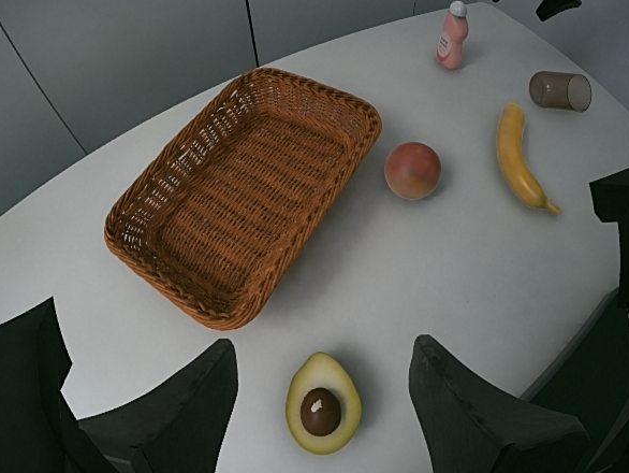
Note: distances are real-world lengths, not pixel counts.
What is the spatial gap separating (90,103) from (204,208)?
1.166 feet

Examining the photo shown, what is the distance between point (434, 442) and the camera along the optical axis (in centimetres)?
9.2

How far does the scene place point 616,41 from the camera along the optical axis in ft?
1.590

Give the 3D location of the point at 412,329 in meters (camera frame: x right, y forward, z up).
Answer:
(0.097, 0.333, -0.092)

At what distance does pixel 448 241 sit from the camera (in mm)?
376

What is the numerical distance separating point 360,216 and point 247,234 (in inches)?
4.96

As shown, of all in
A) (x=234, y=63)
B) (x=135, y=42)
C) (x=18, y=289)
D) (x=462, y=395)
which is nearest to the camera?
(x=462, y=395)

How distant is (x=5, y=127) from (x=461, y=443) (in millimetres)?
691

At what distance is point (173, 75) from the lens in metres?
0.579

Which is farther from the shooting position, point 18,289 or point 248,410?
point 18,289

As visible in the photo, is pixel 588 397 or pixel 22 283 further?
pixel 22 283

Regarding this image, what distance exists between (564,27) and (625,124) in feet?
0.991

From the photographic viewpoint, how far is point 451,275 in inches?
14.06

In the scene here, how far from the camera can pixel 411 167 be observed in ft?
1.170

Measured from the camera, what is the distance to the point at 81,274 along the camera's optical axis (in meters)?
0.368

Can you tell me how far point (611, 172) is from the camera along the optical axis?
0.419 metres

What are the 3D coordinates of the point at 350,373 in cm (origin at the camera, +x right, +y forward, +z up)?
(3.4, 31.6, -12.9)

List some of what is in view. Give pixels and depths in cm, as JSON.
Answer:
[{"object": "clear brown cup", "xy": [558, 84], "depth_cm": 42.3}, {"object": "pink bottle", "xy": [453, 26], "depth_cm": 44.6}, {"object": "red peach", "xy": [406, 166], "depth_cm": 35.8}, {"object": "brown wicker basket", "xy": [227, 298], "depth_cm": 32.2}, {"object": "halved avocado", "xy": [321, 390], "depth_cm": 27.2}, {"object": "yellow banana", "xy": [509, 161], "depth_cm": 38.6}]
